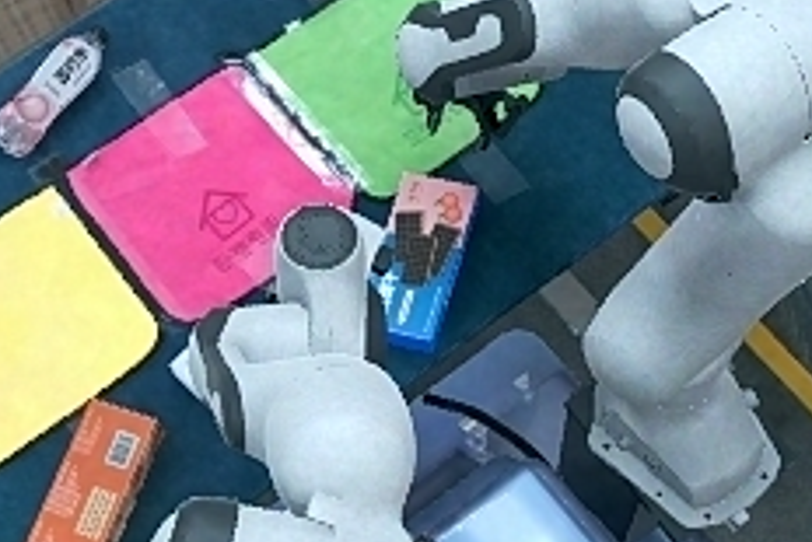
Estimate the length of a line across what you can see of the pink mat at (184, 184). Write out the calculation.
Real size ≈ 30.1 cm
Endpoints: (106, 251), (279, 105)
Size in pixels = √((279 − 106)² + (251 − 105)²) = 226 px
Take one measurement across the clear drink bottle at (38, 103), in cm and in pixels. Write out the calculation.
Real size ≈ 19.9 cm
Endpoints: (0, 146), (97, 38)
Size in pixels = √((97 − 0)² + (146 − 38)²) = 145 px
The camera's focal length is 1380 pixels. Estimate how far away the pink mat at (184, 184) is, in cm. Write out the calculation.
Depth = focal length × real size / size in pixels = 1380 × 30.1 / 226 = 183.8 cm
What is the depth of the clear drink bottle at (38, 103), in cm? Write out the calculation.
Depth = focal length × real size / size in pixels = 1380 × 19.9 / 145 = 189.4 cm
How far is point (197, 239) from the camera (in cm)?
177.3
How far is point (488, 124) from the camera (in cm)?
158.9
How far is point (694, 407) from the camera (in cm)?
145.9
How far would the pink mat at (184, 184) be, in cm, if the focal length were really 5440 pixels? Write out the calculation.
Depth = focal length × real size / size in pixels = 5440 × 30.1 / 226 = 724.5 cm
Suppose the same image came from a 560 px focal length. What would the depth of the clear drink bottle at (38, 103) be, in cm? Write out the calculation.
Depth = focal length × real size / size in pixels = 560 × 19.9 / 145 = 76.9 cm
